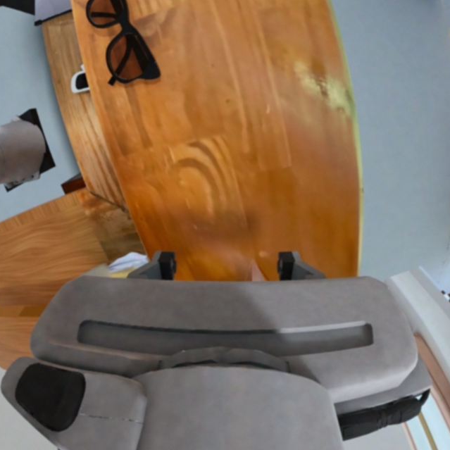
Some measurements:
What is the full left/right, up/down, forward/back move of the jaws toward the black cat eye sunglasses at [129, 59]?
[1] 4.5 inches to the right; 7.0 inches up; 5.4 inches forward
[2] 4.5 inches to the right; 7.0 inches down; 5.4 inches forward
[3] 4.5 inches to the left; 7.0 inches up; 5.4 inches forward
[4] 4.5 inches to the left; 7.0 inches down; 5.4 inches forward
[3] 4.5 inches to the left; 7.0 inches up; 5.4 inches forward

